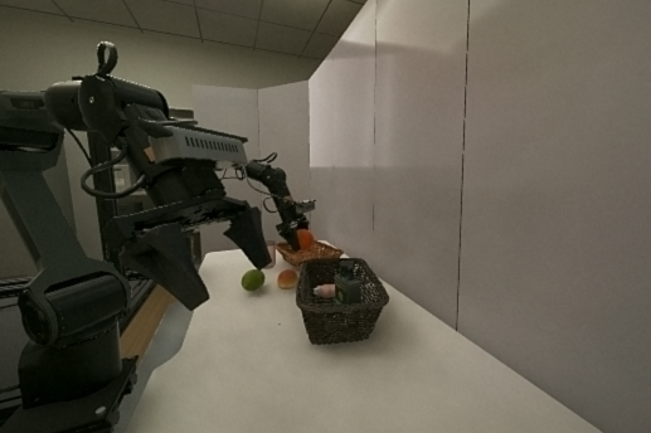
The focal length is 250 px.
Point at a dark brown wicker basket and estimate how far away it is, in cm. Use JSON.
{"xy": [330, 327], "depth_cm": 50.4}
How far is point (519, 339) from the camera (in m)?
0.437
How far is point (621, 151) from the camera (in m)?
0.304
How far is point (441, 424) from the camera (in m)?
0.351
